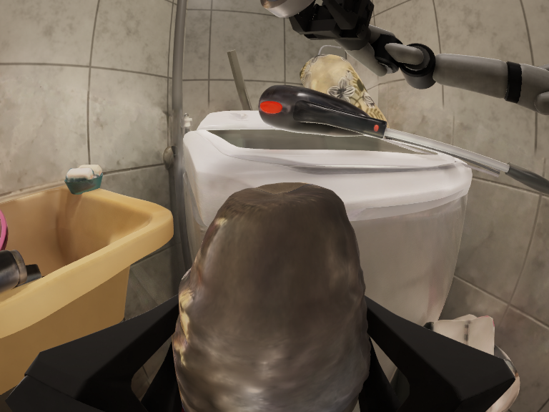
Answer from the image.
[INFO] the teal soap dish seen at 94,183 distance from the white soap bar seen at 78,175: 4.1cm
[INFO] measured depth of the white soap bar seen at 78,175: 44.9cm
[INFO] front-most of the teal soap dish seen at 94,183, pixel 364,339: pixel 364,339
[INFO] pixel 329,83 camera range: 86.0cm
